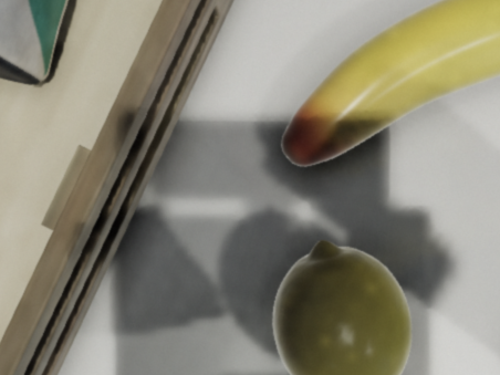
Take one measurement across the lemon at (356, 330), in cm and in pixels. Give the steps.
Real span ≈ 5.3 cm
Endpoints: (274, 303), (410, 348)
Span in pixels = √((410 - 274)² + (348 - 303)²) = 143 px
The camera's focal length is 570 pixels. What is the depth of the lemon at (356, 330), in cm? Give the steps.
Depth = focal length · real span / span in pixels = 570 · 5.3 / 143 = 21.1 cm
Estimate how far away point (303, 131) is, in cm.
22.4
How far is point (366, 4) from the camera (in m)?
0.252
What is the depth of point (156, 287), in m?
0.247
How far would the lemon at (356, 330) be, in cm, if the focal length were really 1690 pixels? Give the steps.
Depth = focal length · real span / span in pixels = 1690 · 5.3 / 143 = 62.6 cm
